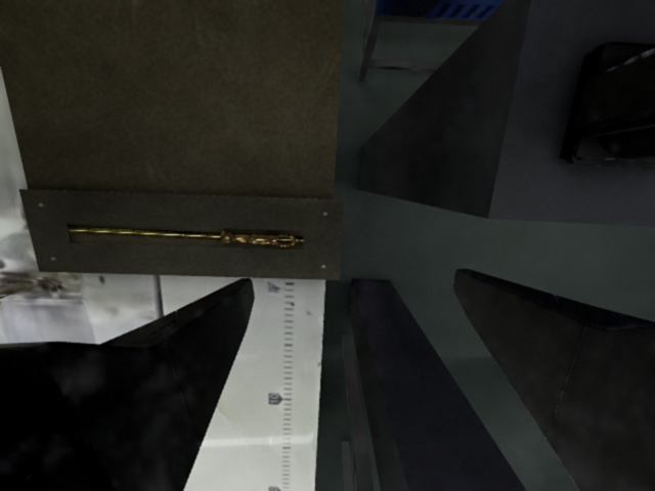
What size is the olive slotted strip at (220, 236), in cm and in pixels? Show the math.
True span ≈ 20.5 cm
Endpoints: (28, 230), (341, 240)
Span in pixels = √((341 - 28)² + (240 - 230)²) = 313 px
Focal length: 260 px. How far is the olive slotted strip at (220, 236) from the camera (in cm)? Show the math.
Distance from the camera = focal length × true span / span in pixels = 260 × 20.5 / 313 = 17.0 cm
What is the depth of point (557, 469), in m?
1.15
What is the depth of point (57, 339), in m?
0.19
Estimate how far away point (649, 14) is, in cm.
14.8
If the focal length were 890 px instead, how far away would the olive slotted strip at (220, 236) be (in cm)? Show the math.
Distance from the camera = focal length × true span / span in pixels = 890 × 20.5 / 313 = 58.3 cm
